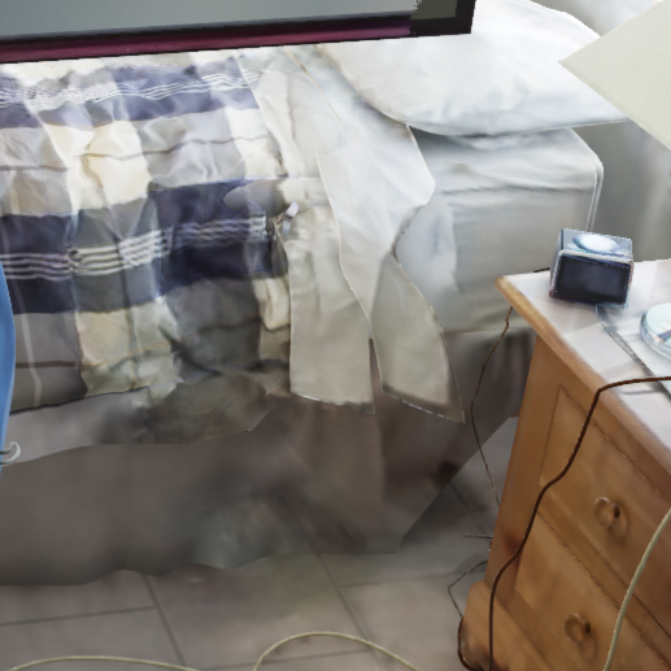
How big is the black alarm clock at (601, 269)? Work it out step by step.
Actual size: about 12.0 cm
Opposite edges: (551, 262), (633, 275)
Size in the image = sqrt((633 - 551)^2 + (275 - 262)^2) = 83 px
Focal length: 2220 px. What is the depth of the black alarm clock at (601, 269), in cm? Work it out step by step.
Depth = focal length * actual size / size in the image = 2220 * 12.0 / 83 = 321.0 cm
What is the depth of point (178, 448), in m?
3.48
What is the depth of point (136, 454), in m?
3.48
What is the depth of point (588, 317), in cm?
302.0
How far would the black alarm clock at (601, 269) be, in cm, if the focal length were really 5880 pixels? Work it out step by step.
Depth = focal length * actual size / size in the image = 5880 * 12.0 / 83 = 850.1 cm
